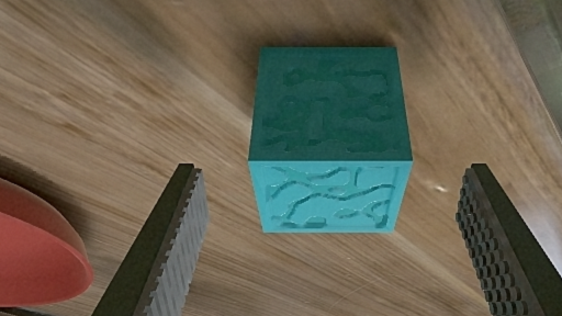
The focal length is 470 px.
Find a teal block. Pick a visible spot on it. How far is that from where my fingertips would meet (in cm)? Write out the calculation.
Where the fingertips would meet: pixel (331, 171), depth ≈ 16.8 cm
Teal block: pixel (317, 183), depth ≈ 15.5 cm
Ahead = object depth − fingertip depth = 15.5 − 16.8 = -1.3 cm
Right of the fingertips ≈ -0.5 cm
Down from the fingertips ≈ 0.3 cm
Straight-line distance = √(ahead² + right² + down²) = √((-1.3)² + (-0.5)² + 0.3²) = 1.4 cm
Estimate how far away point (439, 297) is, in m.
0.401
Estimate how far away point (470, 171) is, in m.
0.149
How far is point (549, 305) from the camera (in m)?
0.103
